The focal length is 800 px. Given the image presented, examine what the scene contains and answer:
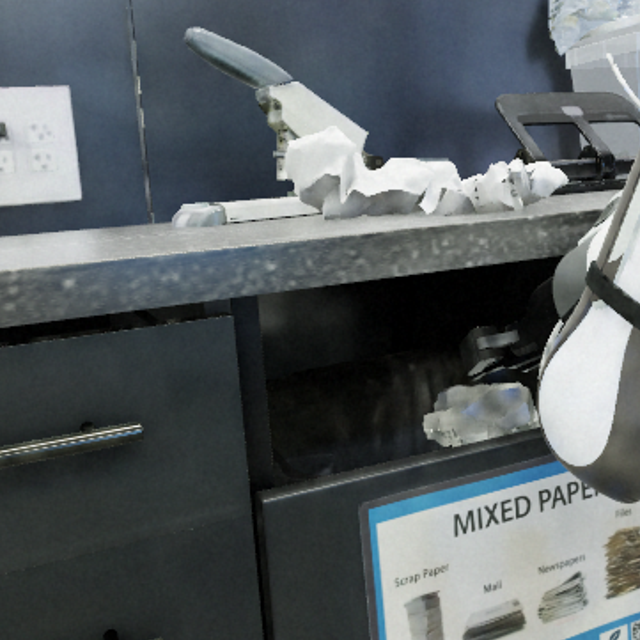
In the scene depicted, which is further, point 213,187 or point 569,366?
point 213,187

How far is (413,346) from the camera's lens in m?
1.28

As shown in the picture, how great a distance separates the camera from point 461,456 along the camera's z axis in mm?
618

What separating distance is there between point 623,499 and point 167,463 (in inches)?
11.25

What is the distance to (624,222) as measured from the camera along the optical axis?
39.6cm

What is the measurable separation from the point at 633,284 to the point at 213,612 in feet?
1.18

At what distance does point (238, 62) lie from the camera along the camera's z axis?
888mm

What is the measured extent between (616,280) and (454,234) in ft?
0.62

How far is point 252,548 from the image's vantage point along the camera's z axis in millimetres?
568

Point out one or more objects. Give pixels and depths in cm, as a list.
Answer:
- white tissue [332, 181]: 74.3 cm

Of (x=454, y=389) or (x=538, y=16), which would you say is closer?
(x=454, y=389)

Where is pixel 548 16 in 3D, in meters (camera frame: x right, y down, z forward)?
(0.388, -0.514, 1.304)

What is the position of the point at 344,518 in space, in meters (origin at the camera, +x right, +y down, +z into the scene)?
(0.019, 0.144, 0.589)

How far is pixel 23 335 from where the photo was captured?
0.97 meters

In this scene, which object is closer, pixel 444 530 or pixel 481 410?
pixel 444 530

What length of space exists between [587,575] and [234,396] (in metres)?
0.35

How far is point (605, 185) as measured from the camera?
3.294 ft

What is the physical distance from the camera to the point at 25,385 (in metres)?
0.50
